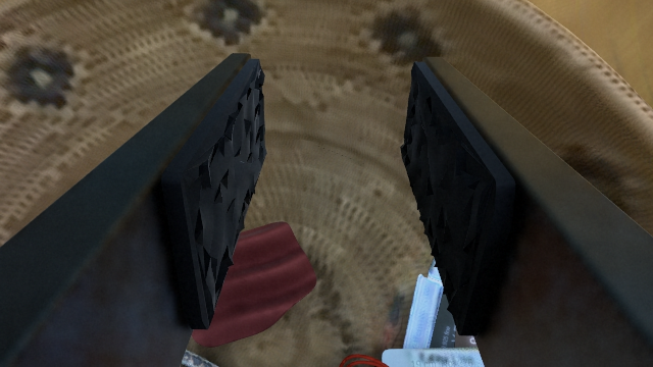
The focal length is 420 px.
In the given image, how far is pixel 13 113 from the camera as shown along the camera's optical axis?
161 mm

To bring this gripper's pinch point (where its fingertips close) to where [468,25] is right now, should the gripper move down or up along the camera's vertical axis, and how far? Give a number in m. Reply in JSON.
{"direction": "up", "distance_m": 0.041}

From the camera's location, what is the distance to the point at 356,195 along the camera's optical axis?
0.17 m

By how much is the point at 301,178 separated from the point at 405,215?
45 mm

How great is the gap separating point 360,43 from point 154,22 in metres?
0.08

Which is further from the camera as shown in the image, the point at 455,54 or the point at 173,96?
the point at 173,96

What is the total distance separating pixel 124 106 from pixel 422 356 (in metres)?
0.15

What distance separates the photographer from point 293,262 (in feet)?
0.51

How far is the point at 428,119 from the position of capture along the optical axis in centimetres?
7.1

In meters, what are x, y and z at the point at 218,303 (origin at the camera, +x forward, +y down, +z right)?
(0.157, 0.044, -0.040)

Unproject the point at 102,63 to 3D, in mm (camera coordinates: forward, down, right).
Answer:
(169, -48, -89)

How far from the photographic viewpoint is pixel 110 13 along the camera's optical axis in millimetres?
162

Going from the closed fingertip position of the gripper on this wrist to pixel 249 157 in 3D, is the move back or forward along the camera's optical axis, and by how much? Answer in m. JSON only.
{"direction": "back", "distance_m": 0.017}

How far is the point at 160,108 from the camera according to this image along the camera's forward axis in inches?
7.22

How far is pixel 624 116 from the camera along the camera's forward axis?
0.13 m

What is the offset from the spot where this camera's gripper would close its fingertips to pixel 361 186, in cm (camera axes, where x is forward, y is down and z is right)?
(8.3, 1.7, 1.3)

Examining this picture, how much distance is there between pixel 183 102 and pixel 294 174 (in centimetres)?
11.7

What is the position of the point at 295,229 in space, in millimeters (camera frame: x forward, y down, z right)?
(170, 19, -12)

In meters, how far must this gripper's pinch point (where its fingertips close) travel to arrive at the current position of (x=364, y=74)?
0.10

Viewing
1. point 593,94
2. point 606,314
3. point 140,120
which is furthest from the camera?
point 140,120

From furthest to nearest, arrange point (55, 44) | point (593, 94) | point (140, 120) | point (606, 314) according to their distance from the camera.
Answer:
point (140, 120) → point (55, 44) → point (593, 94) → point (606, 314)

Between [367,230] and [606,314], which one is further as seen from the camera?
[367,230]

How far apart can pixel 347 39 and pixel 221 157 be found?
0.13 meters

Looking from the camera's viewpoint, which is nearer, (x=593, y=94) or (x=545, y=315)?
(x=545, y=315)

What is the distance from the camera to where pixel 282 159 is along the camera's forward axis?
0.18 metres

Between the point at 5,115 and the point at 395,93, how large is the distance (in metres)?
0.15

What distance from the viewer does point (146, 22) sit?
0.549ft
